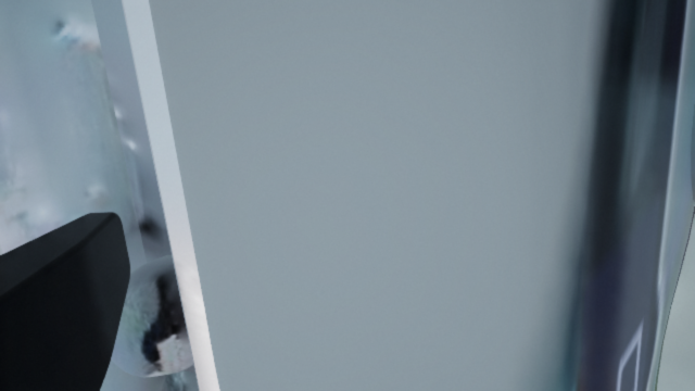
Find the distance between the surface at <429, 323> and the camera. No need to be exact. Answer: approximately 19 centimetres
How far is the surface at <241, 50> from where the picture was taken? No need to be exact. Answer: approximately 20 centimetres
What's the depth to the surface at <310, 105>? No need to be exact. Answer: approximately 19 centimetres
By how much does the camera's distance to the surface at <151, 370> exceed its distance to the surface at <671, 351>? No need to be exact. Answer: approximately 43 centimetres
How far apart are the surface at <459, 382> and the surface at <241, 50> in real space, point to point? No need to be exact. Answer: approximately 10 centimetres
